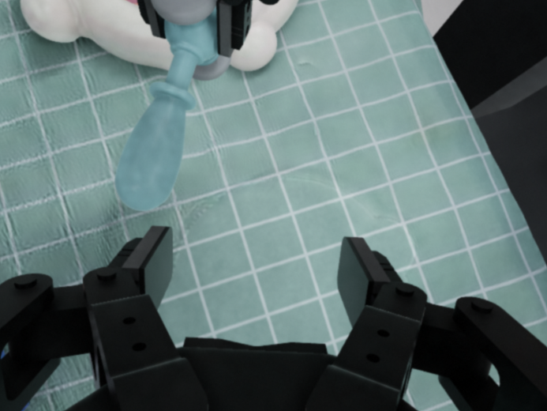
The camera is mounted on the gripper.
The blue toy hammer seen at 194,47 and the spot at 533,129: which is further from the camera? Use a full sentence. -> Comparing the blue toy hammer seen at 194,47 with the spot at 533,129, the object at greater depth is the spot at 533,129.
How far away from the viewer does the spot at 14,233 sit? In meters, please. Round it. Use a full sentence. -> The distance from the camera to the spot at 14,233 is 0.34 metres.
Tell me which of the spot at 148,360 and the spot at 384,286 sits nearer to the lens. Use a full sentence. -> Of the spot at 148,360 and the spot at 384,286, the camera is closer to the spot at 148,360.
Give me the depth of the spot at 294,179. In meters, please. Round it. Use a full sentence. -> By my estimate, the spot at 294,179 is 0.37 metres from the camera.
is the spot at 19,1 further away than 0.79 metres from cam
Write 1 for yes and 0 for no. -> 0
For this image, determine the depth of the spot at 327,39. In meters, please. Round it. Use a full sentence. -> In camera coordinates, the spot at 327,39 has a depth of 0.40 metres.
